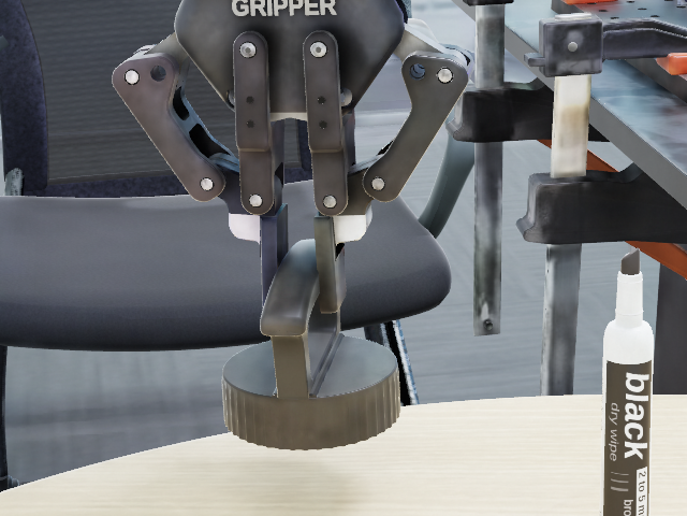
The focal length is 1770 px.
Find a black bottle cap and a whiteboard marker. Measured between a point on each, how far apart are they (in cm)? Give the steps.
Black bottle cap: at (271, 387), depth ≈ 66.7 cm
Whiteboard marker: at (629, 366), depth ≈ 59.4 cm
Gap in the image plane ≈ 12.4 cm
Depth gap = 66.7 − 59.4 = 7.3 cm
Distance = √(gap in the image plane² + depth gap²) = √(12.4² + 7.3²) = 14.4 cm
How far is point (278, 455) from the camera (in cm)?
73.1
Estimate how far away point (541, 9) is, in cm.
118.5
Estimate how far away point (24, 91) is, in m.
2.03
